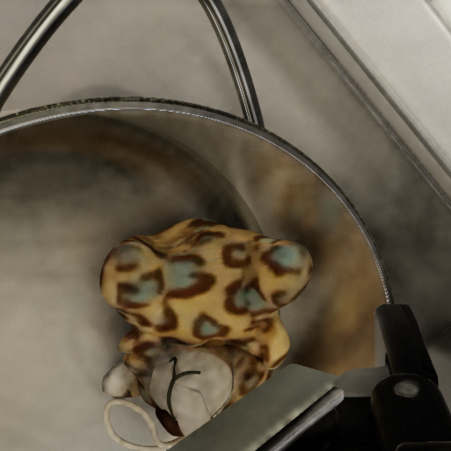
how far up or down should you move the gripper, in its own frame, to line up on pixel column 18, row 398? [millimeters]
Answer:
down 22 millimeters
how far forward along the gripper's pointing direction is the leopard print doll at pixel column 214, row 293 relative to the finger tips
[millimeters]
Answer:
14 millimeters
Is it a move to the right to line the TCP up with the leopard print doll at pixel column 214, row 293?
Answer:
no
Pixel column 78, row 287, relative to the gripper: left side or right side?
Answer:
left
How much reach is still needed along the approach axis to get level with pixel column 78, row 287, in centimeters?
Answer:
2.7 centimeters
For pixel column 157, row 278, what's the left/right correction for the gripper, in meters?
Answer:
left 0.064 meters
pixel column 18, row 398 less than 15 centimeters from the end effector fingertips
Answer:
yes
